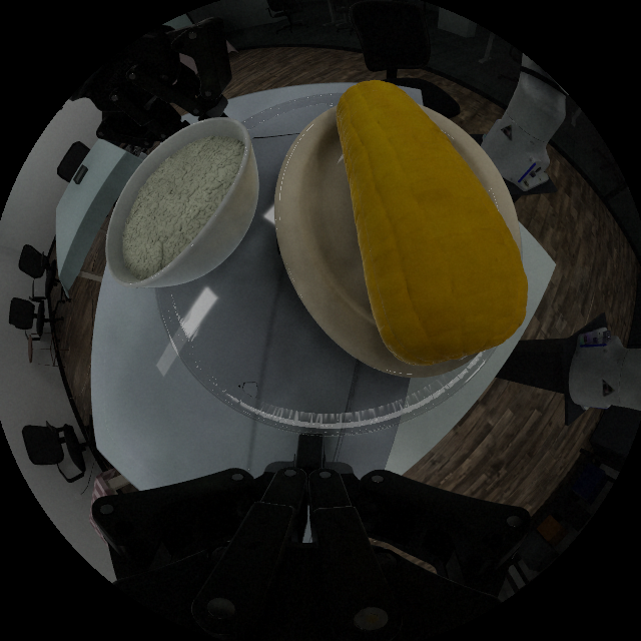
Looking through the camera, the yellow corn cob seen at (476, 301) is about 46 mm away.
The distance from the white bowl seen at (200, 254) to the yellow corn cob seen at (476, 301) is 92 mm.
Measured in 3D, the distance from point (197, 394) to point (105, 282) is 173 mm.
The actual distance between point (193, 418) and point (258, 541) is close to 122 mm.
The range from the camera to the white bowl seen at (200, 254) is 80 mm.
In camera coordinates, point (197, 394) has a depth of 131 mm.
Along the camera's viewing axis, point (223, 128) is 85 mm out.
